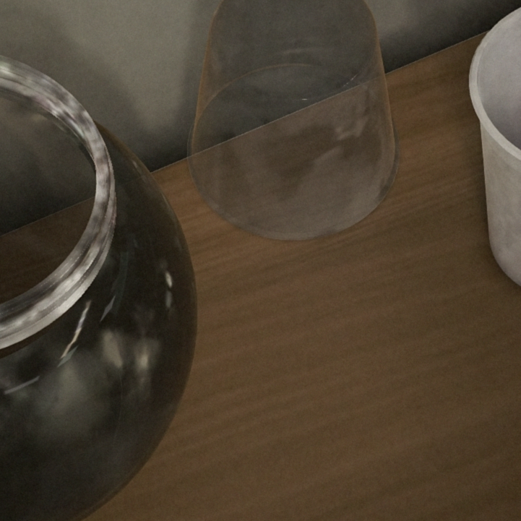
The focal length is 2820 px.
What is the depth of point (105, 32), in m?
1.144
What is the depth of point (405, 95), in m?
1.185
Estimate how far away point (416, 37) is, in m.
1.253
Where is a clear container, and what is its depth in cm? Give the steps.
Pixel: (298, 46)
Endpoints: (199, 86), (395, 124)
Span in the image = √((395 − 199)² + (124 − 86)²) = 200 px
Physical span ≈ 8.4 cm
Depth = focal length × physical span / span in the image = 2820 × 8.4 / 200 = 118.4 cm
